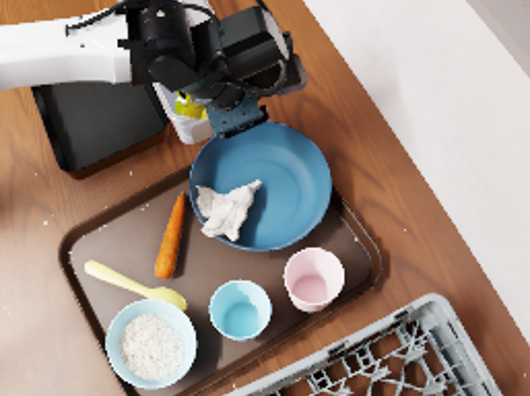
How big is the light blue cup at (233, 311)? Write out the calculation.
Physical size ≈ 7.8 cm
Opposite edges: (210, 311), (270, 311)
Apparent size = 270 - 210 = 60 px
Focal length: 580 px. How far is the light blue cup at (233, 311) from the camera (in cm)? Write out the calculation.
Distance = focal length · physical size / apparent size = 580 · 7.8 / 60 = 75.4 cm
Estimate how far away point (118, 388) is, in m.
0.71
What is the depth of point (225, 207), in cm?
79.8
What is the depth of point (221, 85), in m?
0.64
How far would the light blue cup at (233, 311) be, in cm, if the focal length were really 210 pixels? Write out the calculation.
Distance = focal length · physical size / apparent size = 210 · 7.8 / 60 = 27.3 cm
